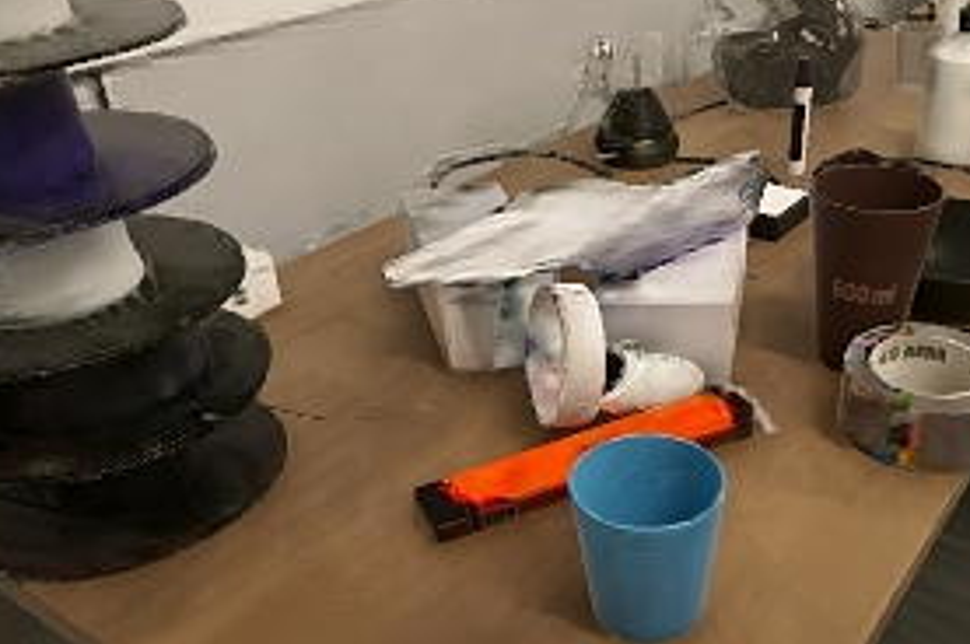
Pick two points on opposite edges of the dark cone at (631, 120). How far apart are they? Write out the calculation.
Real size ≈ 12.2 cm
Endpoints: (620, 56), (641, 171)
Size in the image = sqrt((641 - 620)^2 + (171 - 56)^2) = 117 px
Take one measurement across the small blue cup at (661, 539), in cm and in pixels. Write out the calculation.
Real size ≈ 6.7 cm
Endpoints: (577, 539), (716, 539)
Size in the image = 716 - 577 = 139 px
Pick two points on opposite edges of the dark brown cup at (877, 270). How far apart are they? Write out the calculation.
Real size ≈ 12.1 cm
Endpoints: (877, 164), (877, 329)
Size in the image = 329 - 164 = 165 px
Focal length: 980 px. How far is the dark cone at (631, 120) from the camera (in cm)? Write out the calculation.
Depth = focal length * real size / size in the image = 980 * 12.2 / 117 = 102.2 cm
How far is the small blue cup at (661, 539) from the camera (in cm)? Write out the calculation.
Depth = focal length * real size / size in the image = 980 * 6.7 / 139 = 47.2 cm
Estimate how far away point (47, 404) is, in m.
0.517
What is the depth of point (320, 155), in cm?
92.6
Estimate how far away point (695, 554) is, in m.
0.467
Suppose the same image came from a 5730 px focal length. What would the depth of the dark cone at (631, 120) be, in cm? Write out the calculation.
Depth = focal length * real size / size in the image = 5730 * 12.2 / 117 = 597.5 cm
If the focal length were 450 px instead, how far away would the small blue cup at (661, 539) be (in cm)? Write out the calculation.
Depth = focal length * real size / size in the image = 450 * 6.7 / 139 = 21.7 cm
